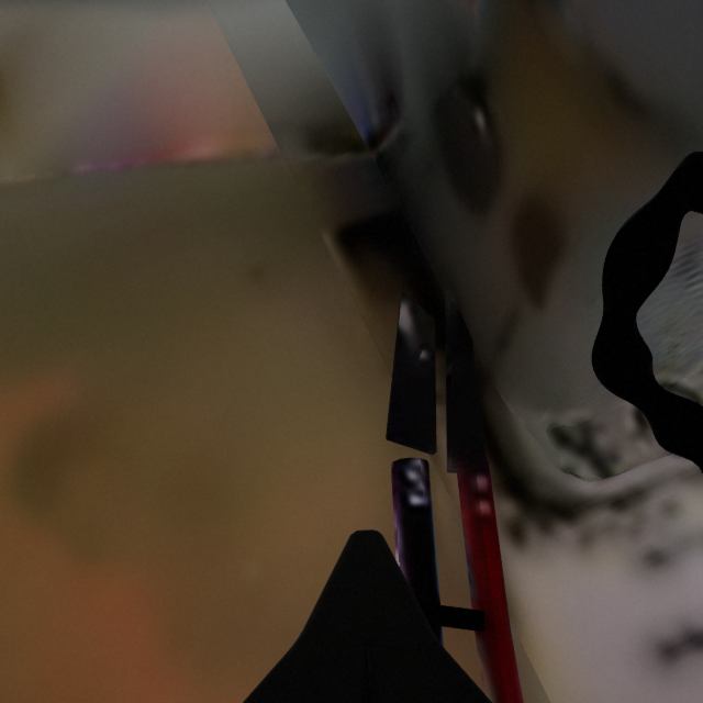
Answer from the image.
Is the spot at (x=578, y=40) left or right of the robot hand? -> Right.
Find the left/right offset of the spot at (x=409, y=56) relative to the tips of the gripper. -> 0.009 meters right.
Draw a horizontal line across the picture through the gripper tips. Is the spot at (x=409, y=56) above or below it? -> Above.
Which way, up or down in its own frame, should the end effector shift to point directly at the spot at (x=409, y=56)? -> Up.
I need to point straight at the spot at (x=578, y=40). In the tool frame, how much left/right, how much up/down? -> 0.028 meters right, 0.075 meters up.
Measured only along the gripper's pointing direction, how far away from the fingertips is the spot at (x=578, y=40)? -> Approximately 0.020 meters.
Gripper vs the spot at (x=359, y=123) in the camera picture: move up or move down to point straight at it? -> Up.
